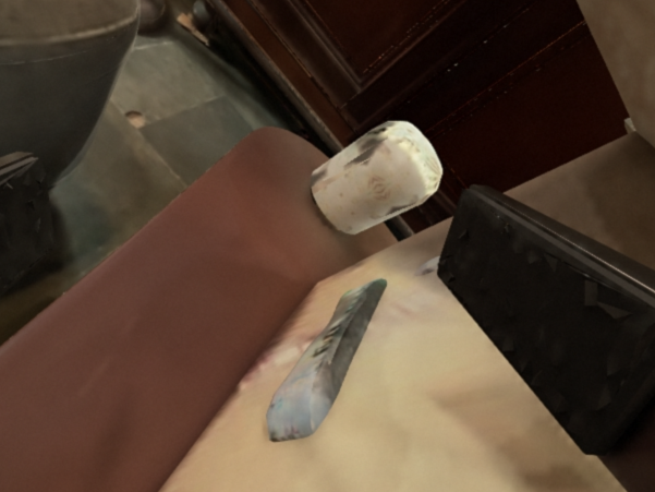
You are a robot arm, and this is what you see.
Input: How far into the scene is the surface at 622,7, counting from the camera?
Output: 20.2 cm
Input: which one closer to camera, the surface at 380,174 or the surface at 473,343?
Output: The surface at 473,343
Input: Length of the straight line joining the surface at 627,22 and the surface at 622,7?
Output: 0.8 cm
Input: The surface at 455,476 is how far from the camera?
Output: 14.4 cm
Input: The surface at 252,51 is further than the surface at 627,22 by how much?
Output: 107.7 cm
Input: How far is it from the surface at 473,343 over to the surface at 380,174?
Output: 34.1 cm
